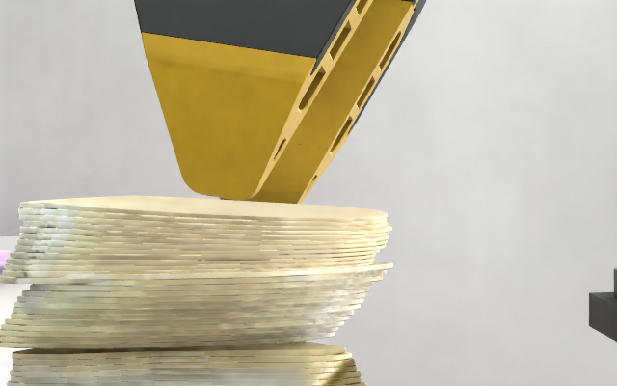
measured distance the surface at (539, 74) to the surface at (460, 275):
0.1 m
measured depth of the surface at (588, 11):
1.2 m
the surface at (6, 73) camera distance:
1.2 m
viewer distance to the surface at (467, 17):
1.2 m
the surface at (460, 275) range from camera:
1.2 m
